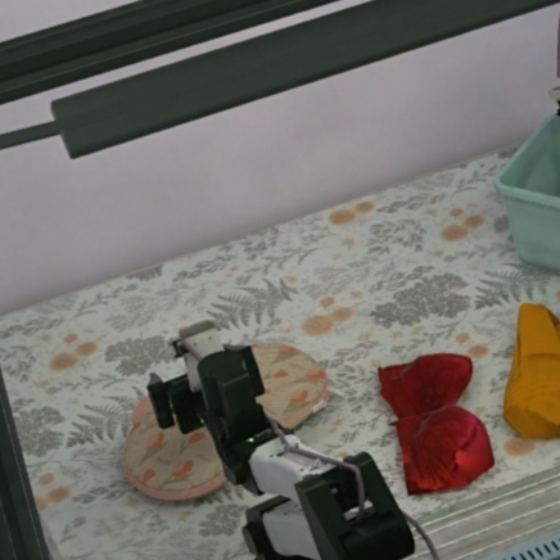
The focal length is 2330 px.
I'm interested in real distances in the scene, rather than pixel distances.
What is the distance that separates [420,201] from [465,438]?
61.8 cm

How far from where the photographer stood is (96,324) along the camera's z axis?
3379 mm

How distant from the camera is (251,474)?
272.9 centimetres

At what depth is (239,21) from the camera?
6.828ft

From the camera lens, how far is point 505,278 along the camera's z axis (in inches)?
131.46

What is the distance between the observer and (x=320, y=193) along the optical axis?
139.68 inches

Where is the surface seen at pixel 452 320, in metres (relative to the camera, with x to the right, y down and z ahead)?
(0.243, 0.057, 3.275)

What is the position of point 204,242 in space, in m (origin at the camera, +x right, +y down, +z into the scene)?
(-0.113, -0.057, 3.516)

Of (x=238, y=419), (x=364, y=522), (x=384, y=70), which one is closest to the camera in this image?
(x=364, y=522)

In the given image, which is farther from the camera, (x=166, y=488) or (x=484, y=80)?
(x=484, y=80)

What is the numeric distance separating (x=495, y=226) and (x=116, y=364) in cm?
60.3

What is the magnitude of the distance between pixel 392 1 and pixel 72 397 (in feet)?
4.020

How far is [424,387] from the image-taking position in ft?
10.193

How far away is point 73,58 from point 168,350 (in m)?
1.288

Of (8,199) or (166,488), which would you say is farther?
(8,199)

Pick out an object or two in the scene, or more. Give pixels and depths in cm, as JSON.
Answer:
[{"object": "red bra", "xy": [441, 461], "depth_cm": 299.1}, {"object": "orange bra", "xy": [536, 412], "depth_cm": 302.7}]

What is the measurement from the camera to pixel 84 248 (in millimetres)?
3443

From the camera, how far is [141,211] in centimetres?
344.6
